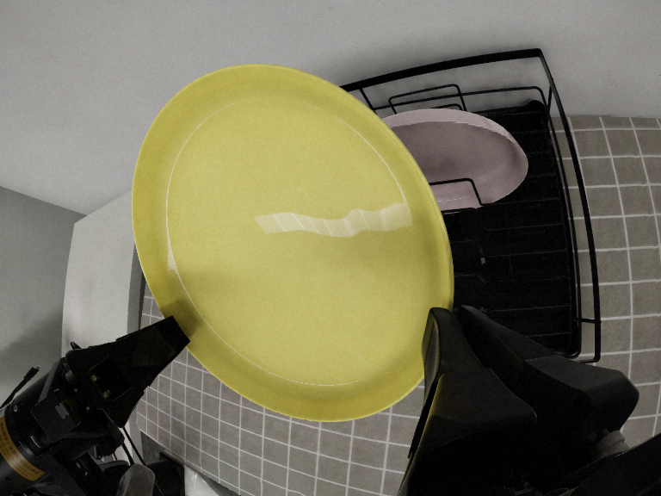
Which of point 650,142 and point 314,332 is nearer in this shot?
point 314,332

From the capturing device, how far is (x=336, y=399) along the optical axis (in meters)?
0.17

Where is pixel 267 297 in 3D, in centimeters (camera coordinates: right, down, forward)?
(-3.4, 2.6, 17.2)

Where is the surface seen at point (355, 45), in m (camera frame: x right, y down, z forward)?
(0.026, -0.211, 0.296)

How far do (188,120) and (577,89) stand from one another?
1.337ft

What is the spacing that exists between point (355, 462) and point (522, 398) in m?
0.38

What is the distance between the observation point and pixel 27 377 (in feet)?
0.76

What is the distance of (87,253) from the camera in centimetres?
88.9

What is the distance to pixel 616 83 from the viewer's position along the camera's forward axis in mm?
243

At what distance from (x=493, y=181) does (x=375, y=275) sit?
24.9 cm

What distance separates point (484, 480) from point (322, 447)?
0.41 meters

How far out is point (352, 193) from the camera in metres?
0.13

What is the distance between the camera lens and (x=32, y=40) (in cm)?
23.1

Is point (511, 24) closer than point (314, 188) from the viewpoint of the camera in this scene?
No

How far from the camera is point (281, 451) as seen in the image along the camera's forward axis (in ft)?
1.35

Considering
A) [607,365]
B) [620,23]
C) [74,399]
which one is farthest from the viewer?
[607,365]

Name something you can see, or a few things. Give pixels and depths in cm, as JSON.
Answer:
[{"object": "yellow plate", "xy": [225, 220], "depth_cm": 16.6}, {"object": "black dish rack", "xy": [594, 265], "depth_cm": 19.1}]

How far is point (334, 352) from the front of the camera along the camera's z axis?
165 millimetres
